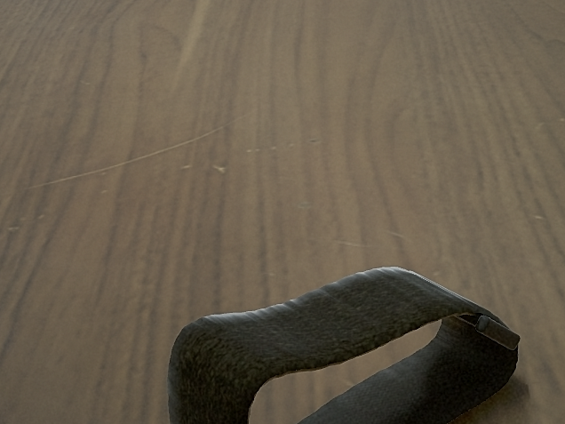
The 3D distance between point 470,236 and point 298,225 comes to 53 millimetres.
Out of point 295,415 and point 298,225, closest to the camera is point 295,415.
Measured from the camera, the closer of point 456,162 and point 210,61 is point 456,162.
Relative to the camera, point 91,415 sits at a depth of 263 millimetres.
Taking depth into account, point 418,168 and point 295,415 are 129 millimetres apart.
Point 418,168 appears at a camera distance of 362 millimetres.
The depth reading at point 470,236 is 324 millimetres.
